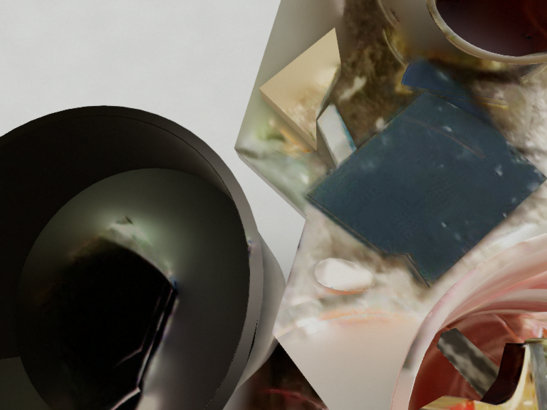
From the viewpoint of this photo, the small white strip near x=339, y=151 is 411mm away.
Relative to the camera, the dark blue square near x=441, y=168 sits at a depth of 398mm.
Point x=126, y=188 lies at roughly 755mm from the camera.
The mottled grey scraper near x=464, y=356 is at a depth of 349mm.
